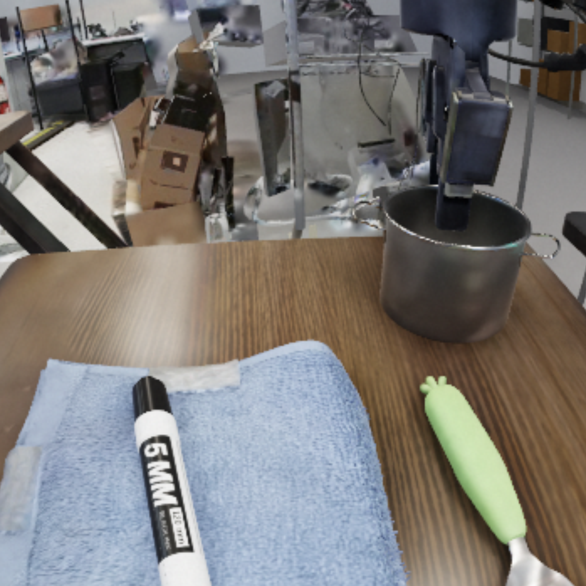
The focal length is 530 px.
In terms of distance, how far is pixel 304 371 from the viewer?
25.3 centimetres

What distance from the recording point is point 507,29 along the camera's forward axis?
0.876 ft

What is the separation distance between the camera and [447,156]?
0.938 ft

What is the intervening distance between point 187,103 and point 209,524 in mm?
1985

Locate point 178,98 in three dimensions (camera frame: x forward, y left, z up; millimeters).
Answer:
(1926, 423, 761)

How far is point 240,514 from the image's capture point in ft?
0.608

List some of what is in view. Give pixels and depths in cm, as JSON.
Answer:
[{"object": "metal pot", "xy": [437, 279], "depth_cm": 29.6}]

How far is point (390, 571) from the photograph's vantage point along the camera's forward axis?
0.164 metres

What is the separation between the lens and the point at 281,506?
0.188m

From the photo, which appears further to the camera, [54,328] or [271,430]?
[54,328]

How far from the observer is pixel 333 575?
0.164m

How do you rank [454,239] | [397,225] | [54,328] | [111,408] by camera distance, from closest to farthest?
[111,408], [397,225], [54,328], [454,239]

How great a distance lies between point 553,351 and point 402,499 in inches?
6.08

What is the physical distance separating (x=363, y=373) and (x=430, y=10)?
0.684 feet

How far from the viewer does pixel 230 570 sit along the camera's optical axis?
163mm

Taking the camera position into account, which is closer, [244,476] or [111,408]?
[244,476]

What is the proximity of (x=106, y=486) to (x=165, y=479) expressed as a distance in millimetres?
32

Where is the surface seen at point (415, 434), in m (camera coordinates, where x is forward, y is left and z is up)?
(0.254, -0.063, -0.069)
